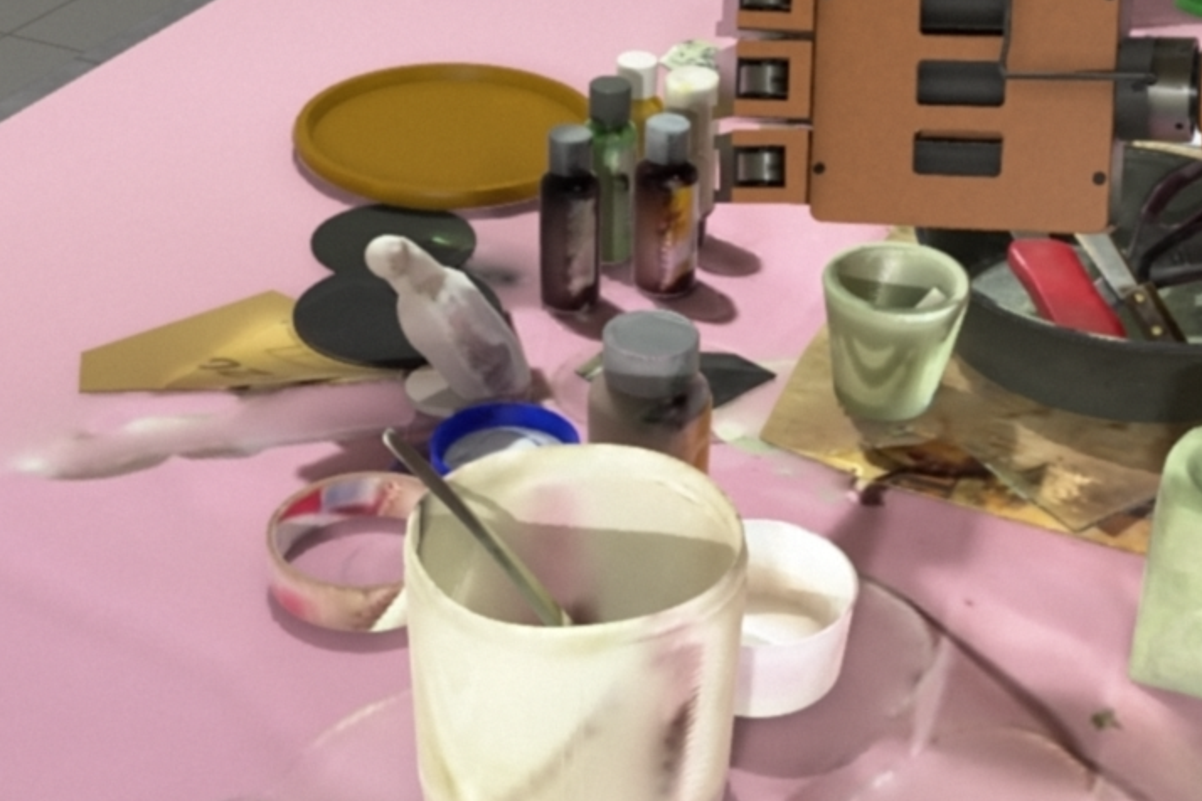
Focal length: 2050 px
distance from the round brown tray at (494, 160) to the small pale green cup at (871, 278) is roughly 315 millimetres
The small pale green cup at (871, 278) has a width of 67 millimetres.
